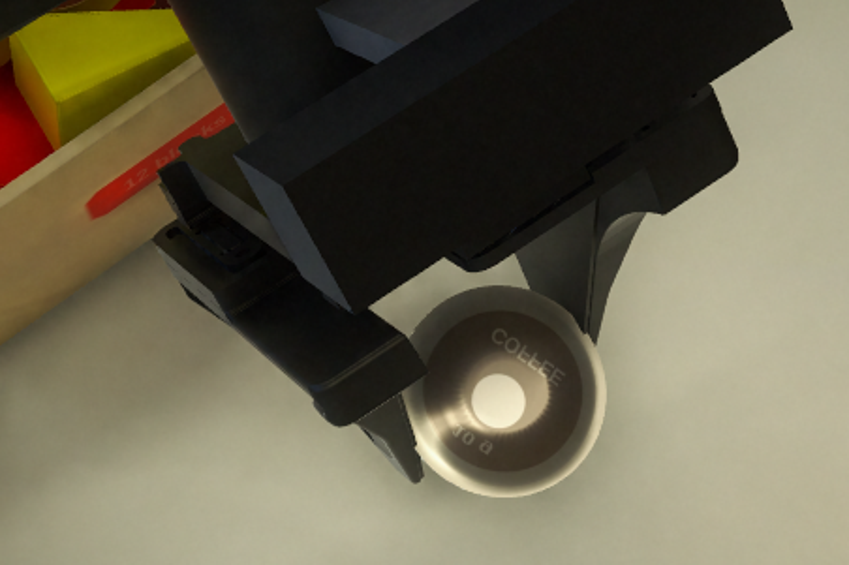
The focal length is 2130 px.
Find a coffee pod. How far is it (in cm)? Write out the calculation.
Pixel: (506, 380)
Opposite edges: (504, 285), (504, 496)
Span in the image = 496 - 285 = 211 px
Actual span ≈ 5.0 cm
Depth = focal length * actual span / span in the image = 2130 * 5.0 / 211 = 50.5 cm
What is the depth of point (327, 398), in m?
0.397
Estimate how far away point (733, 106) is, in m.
0.590
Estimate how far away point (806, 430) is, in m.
0.558
